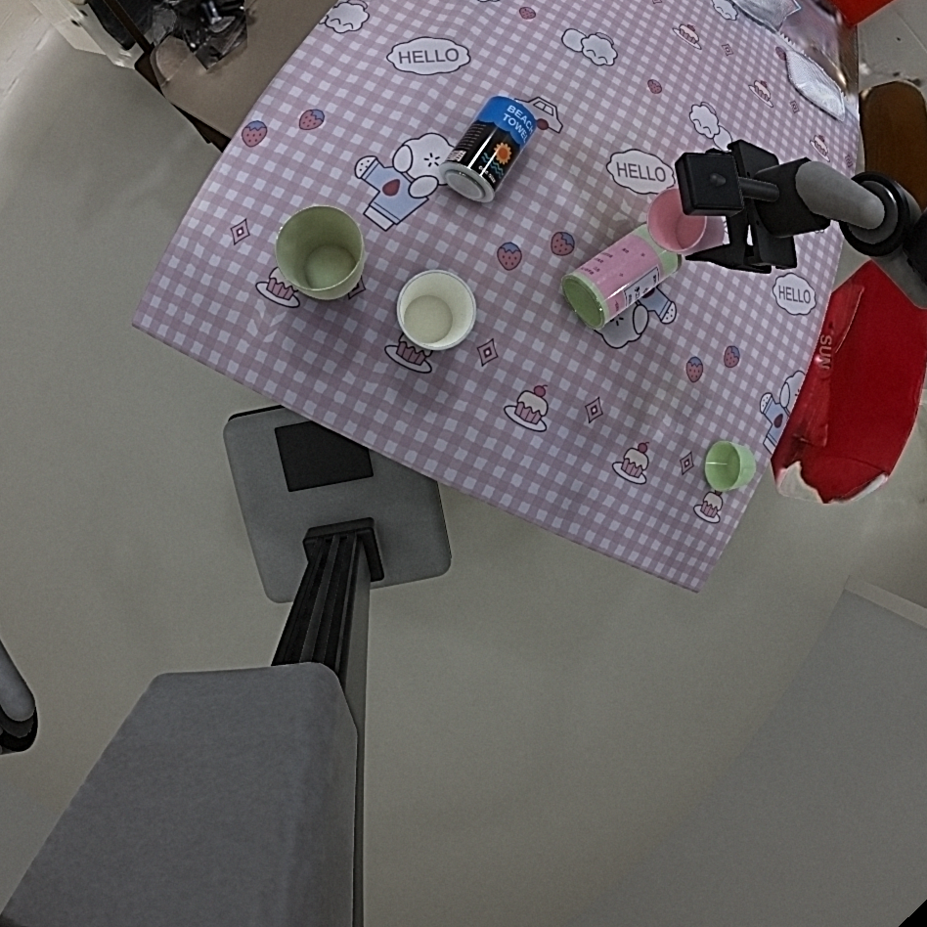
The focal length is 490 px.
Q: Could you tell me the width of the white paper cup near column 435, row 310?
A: 7.2 cm
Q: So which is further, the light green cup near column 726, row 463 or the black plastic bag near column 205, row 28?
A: the black plastic bag
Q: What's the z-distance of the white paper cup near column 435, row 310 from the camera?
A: 52.1 cm
